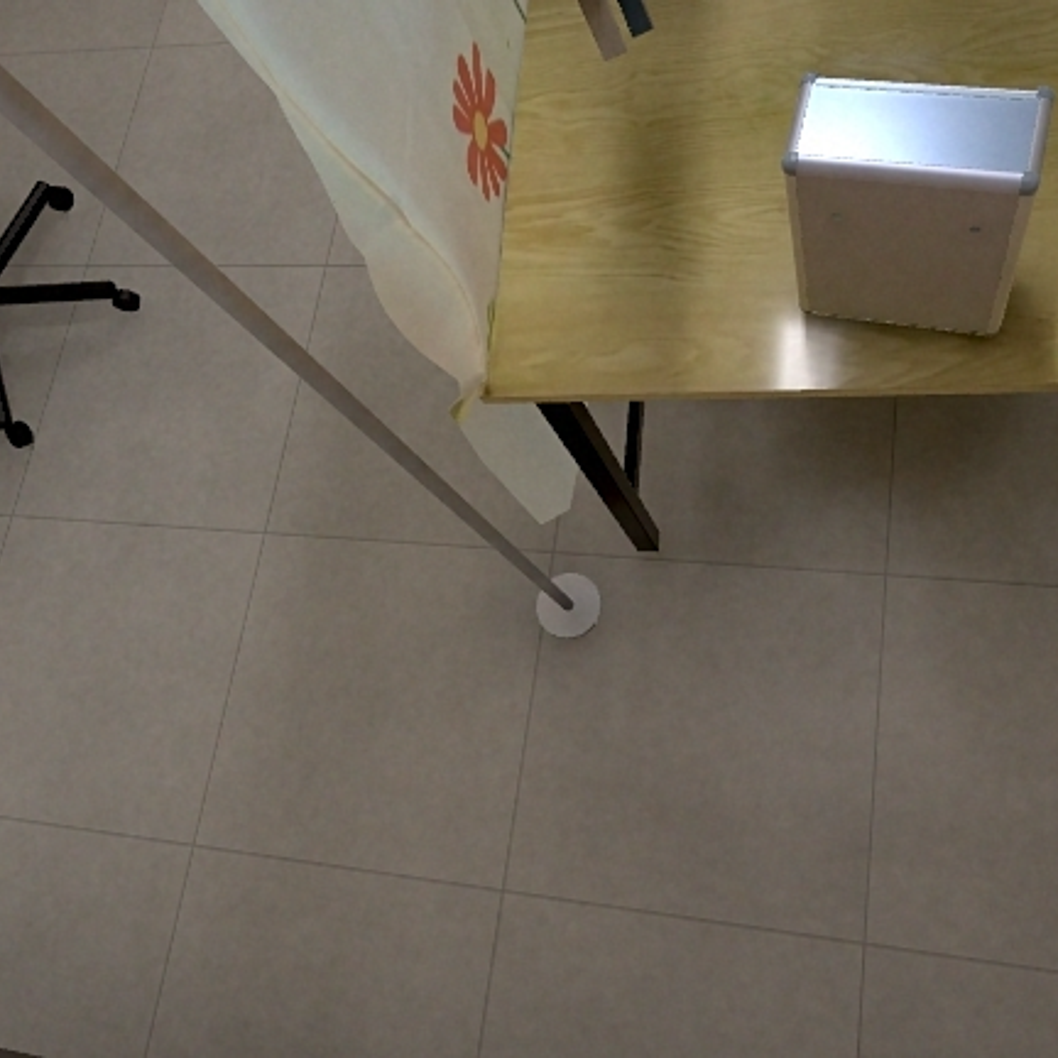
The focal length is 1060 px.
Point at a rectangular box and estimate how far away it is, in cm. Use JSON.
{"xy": [949, 199], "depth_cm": 90.3}
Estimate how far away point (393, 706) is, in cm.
194.1
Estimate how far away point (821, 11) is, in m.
1.296
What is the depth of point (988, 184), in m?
0.872
